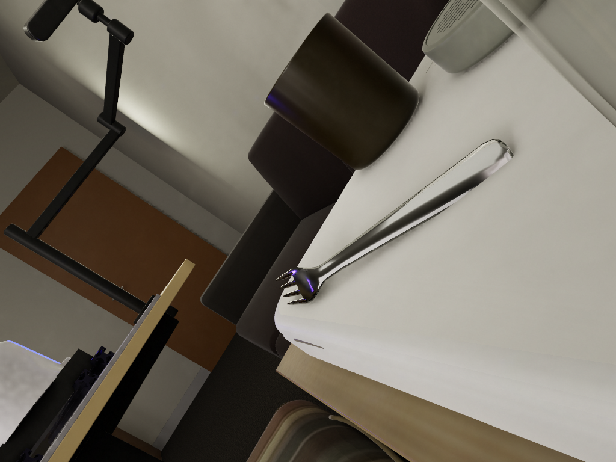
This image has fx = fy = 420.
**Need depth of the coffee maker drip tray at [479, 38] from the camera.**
Depth: 10.1 inches.

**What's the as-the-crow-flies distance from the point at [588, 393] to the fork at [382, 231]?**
5.2 inches or so.

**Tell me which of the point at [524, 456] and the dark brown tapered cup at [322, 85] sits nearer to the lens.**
Looks like the point at [524, 456].

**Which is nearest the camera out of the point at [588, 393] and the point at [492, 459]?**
The point at [588, 393] is in front.

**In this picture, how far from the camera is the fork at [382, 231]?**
Looks like 8.5 inches.

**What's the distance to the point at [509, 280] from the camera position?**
Close to 5.0 inches.

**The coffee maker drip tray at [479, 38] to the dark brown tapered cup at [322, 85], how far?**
Best guess: 4.3 inches.

